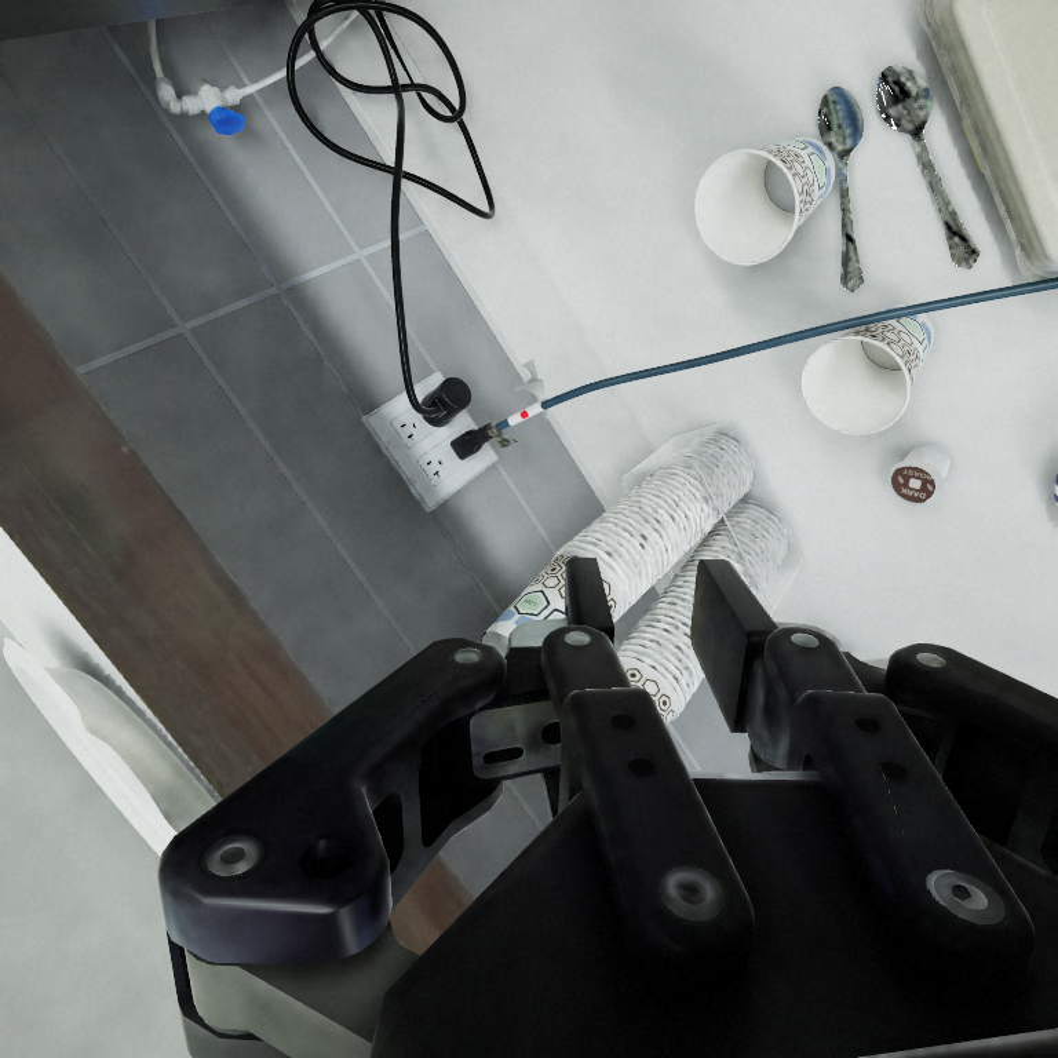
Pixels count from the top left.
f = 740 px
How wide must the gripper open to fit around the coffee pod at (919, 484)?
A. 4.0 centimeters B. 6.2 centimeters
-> B
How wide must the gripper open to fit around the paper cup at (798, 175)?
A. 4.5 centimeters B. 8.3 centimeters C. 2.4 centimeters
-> B
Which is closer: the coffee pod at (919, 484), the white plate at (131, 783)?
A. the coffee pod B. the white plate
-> B
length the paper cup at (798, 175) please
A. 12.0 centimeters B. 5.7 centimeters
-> A
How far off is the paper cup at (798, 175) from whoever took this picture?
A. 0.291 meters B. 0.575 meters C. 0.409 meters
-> B
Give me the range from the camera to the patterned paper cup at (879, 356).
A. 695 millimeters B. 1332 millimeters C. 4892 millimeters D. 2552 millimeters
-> A
